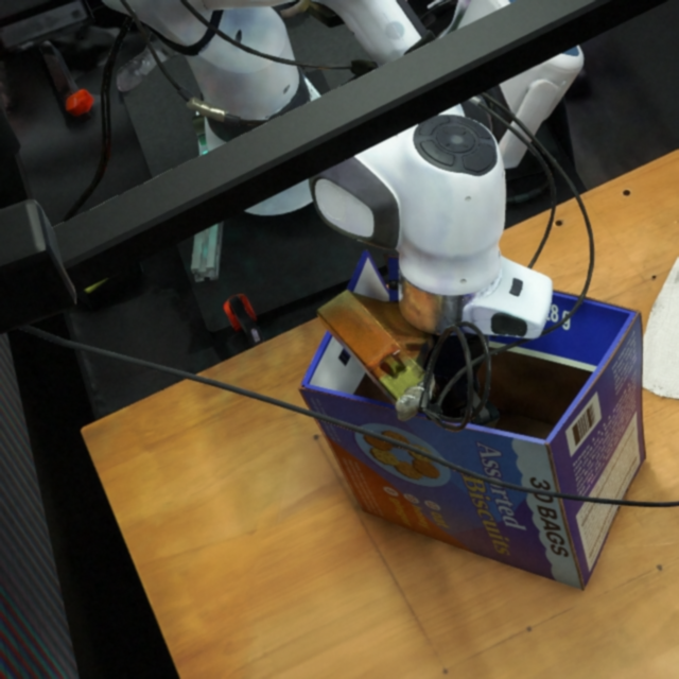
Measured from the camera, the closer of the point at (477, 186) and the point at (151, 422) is the point at (477, 186).
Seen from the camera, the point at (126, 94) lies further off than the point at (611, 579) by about 0.6 m.
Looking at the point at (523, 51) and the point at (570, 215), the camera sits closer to the point at (523, 51).
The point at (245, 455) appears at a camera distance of 1.9 m.
